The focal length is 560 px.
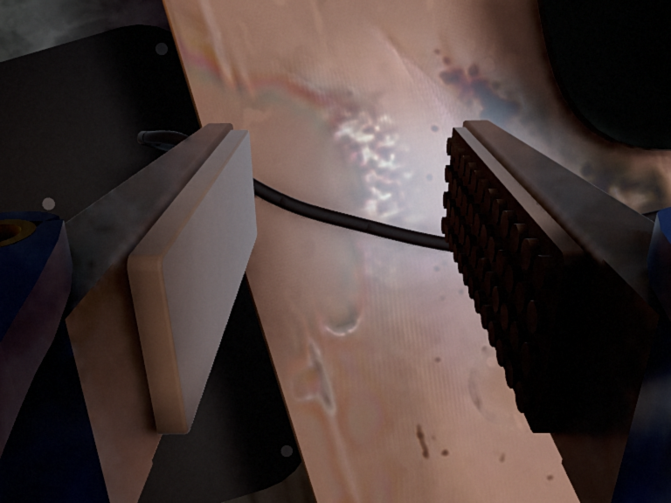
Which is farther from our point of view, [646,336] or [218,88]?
[218,88]

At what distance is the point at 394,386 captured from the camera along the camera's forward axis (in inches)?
10.71

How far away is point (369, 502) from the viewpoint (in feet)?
0.898

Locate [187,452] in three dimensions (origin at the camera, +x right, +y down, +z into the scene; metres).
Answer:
(-0.151, 0.205, 0.572)

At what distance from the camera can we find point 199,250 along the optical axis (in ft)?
0.205

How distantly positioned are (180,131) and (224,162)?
51.2cm

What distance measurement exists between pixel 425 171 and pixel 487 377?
104mm

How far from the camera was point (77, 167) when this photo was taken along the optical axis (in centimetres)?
55.7

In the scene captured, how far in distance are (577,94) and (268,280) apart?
0.536ft

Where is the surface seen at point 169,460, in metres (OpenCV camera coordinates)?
(-0.169, 0.213, 0.572)

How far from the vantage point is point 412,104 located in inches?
10.50

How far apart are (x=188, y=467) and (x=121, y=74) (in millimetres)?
400

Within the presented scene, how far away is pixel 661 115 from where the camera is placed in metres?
0.252

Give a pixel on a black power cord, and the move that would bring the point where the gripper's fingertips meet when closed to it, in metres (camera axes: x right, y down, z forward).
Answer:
(279, 197), offset (-0.028, -0.013, 0.159)

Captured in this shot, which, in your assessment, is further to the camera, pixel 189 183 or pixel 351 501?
pixel 351 501

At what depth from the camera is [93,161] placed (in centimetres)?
55.7

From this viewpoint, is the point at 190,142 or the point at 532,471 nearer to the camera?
the point at 190,142

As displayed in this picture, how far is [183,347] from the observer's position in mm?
56
